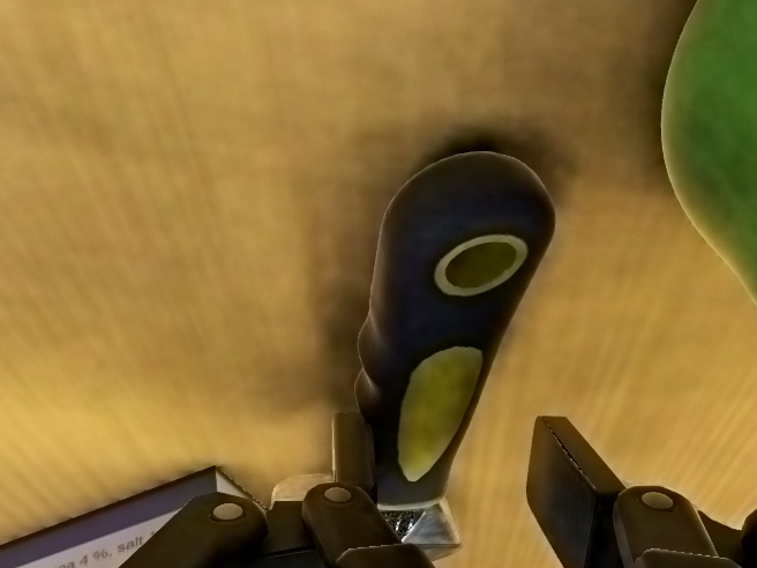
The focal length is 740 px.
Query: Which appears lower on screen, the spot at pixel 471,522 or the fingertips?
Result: The spot at pixel 471,522 is lower in the photo.
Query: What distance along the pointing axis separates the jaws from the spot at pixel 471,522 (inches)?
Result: Along the tool axis, the spot at pixel 471,522 sits beyond the tool tip by 2.6 in.
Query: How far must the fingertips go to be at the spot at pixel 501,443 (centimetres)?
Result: From the end effector fingertips to the spot at pixel 501,443 it is 4.4 cm.
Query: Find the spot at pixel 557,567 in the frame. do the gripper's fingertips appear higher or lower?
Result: In the frame, the gripper's fingertips appear higher than the spot at pixel 557,567.
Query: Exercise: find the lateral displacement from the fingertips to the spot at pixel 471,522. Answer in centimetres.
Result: Laterally, the spot at pixel 471,522 lies away from the gripper tips by 2.4 cm to the right.
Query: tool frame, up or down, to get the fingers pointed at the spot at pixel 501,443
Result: In the end effector's frame, pointing straight at the spot at pixel 501,443 requires the gripper to move down.
